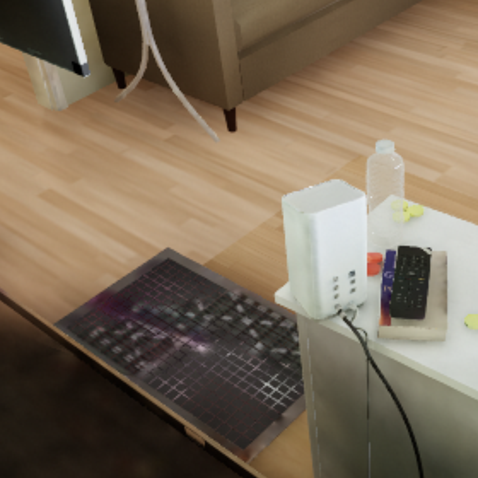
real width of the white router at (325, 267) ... 0.13 m
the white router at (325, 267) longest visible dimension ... 0.21 m
